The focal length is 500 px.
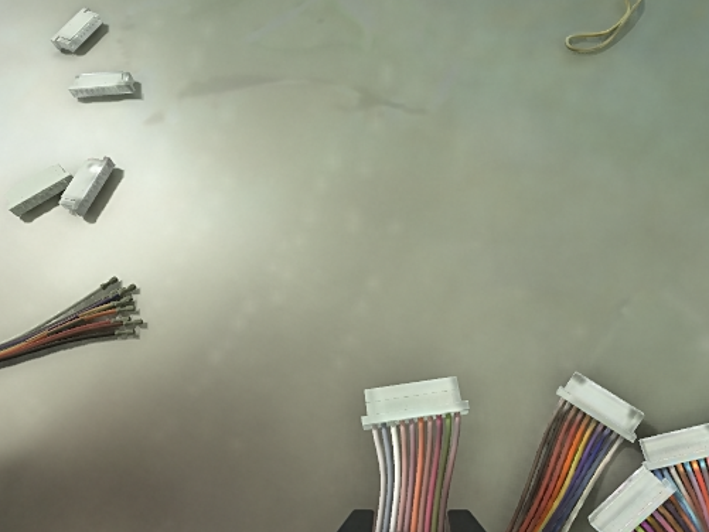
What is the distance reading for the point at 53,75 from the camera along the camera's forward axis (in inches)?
9.03

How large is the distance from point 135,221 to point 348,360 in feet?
0.308

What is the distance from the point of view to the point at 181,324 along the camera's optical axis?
0.167 meters

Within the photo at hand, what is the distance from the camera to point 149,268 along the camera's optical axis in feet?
0.586

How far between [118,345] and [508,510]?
0.129 m

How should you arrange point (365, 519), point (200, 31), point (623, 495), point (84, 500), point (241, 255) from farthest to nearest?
point (200, 31), point (241, 255), point (84, 500), point (623, 495), point (365, 519)

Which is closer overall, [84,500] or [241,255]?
[84,500]

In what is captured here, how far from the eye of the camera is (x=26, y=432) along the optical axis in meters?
0.155

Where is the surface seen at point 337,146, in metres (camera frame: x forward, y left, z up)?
(0.197, 0.005, 0.044)

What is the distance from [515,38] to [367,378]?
0.159 metres

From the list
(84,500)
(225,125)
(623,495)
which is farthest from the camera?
(225,125)

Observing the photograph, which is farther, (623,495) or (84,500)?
(84,500)

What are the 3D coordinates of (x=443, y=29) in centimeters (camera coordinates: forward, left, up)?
(22.3, -3.9, 10.1)

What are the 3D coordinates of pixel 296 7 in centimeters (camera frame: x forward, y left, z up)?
(23.8, 2.4, 11.3)

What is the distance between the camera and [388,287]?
165mm

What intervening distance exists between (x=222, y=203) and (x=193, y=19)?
0.333ft

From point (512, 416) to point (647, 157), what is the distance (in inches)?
4.41

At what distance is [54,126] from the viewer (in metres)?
0.215

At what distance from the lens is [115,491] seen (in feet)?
0.469

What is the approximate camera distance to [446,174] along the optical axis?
0.609ft

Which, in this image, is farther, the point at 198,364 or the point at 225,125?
the point at 225,125

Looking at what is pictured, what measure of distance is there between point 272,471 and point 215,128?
0.133 metres

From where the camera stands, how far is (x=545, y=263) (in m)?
0.164
